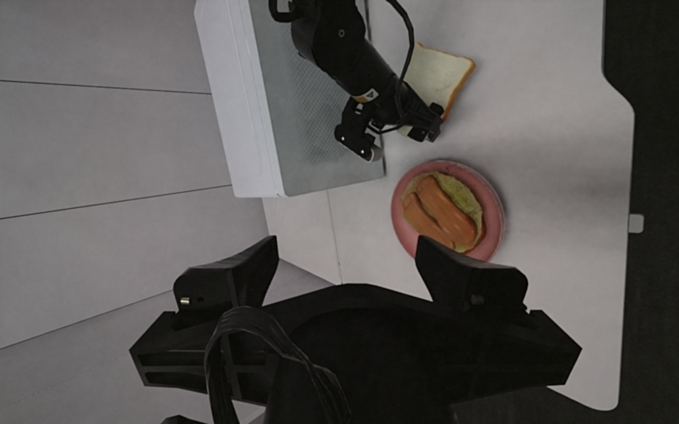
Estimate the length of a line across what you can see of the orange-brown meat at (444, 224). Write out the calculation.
Real span ≈ 12.7 cm
Edges: (415, 191), (462, 244)
Span in pixels = √((462 − 415)² + (244 − 191)²) = 71 px
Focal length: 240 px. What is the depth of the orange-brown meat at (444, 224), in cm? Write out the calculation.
Distance from the camera = focal length × real span / span in pixels = 240 × 12.7 / 71 = 42.9 cm
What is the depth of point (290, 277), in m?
0.960
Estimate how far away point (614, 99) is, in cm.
26.4
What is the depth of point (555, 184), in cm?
31.8
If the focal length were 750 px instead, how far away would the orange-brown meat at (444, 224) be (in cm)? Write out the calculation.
Distance from the camera = focal length × real span / span in pixels = 750 × 12.7 / 71 = 134.2 cm
